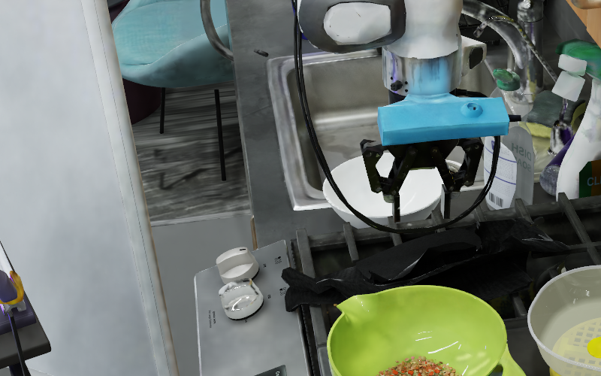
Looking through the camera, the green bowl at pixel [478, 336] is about 1.32 meters away.
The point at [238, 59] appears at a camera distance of 2.32 meters.
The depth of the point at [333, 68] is 2.28 meters.
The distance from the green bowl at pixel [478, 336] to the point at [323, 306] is 0.28 meters.
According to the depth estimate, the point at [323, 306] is 1.55 meters from the camera.
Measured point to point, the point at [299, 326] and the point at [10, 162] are 0.87 meters apart.
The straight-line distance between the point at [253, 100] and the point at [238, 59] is 0.18 meters.
